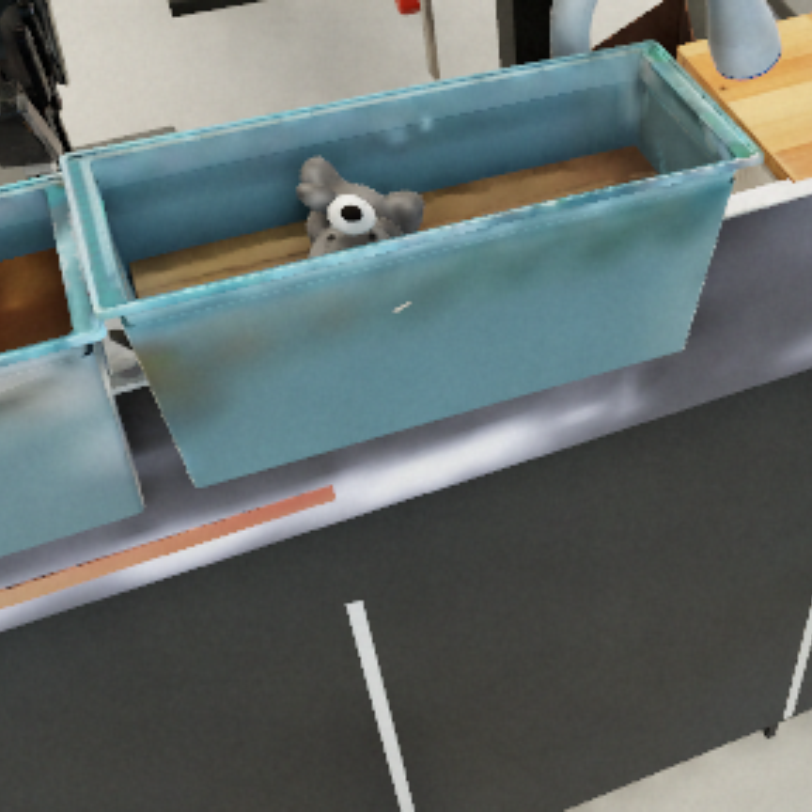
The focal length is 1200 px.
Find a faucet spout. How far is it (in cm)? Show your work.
Location: (759, 40)
Endpoints: (708, 40), (780, 40)
Span in the image = 780 - 708 = 72 px
Actual span ≈ 3.6 cm
Depth = focal length × actual span / span in the image = 1200 × 3.6 / 72 = 60.0 cm
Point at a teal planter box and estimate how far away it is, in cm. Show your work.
Location: (537, 266)
Endpoints: (121, 323), (727, 201)
Span in the image = √((727 - 121)² + (323 - 201)²) = 618 px
Actual span ≈ 24.6 cm
Depth = focal length × actual span / span in the image = 1200 × 24.6 / 618 = 47.8 cm
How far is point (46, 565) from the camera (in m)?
0.554
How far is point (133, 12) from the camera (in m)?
1.988
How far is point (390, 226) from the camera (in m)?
0.490
